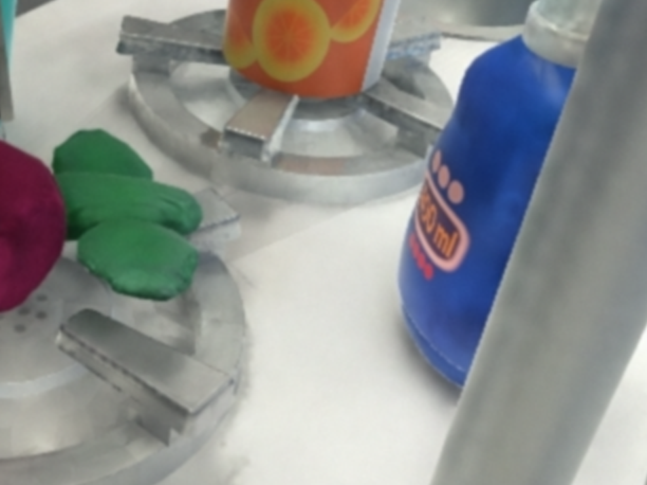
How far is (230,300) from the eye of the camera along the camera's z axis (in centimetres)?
31.6

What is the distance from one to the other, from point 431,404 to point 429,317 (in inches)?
1.03

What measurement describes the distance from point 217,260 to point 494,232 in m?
0.09

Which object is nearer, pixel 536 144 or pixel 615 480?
pixel 536 144

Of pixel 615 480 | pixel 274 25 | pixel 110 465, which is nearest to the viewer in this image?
pixel 110 465

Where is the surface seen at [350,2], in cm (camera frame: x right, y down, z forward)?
(0.9, -8.4, 36.8)

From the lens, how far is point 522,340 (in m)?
0.17

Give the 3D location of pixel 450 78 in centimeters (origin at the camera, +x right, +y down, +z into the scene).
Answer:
(5.8, -7.5, 47.6)

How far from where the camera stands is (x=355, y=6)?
0.37 m

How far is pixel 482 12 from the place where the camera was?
631 millimetres

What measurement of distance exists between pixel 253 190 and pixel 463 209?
113 mm

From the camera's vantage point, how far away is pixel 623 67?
0.462ft

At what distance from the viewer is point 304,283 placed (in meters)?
0.34

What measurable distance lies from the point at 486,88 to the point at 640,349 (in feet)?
0.40

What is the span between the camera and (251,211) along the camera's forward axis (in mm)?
372

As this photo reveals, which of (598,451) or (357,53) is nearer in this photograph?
(598,451)

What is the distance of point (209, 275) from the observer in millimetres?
323
